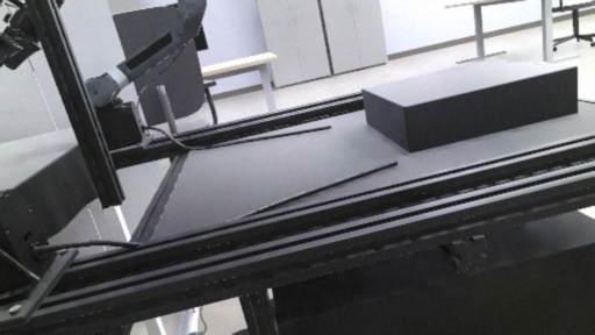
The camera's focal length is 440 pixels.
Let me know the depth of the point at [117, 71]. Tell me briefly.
Around 921mm.
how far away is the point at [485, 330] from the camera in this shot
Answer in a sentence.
The point at [485, 330] sits about 626mm away.
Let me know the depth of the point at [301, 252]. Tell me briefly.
380mm or so.
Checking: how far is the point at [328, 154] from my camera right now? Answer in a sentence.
The camera is 711mm from the point at [328, 154].
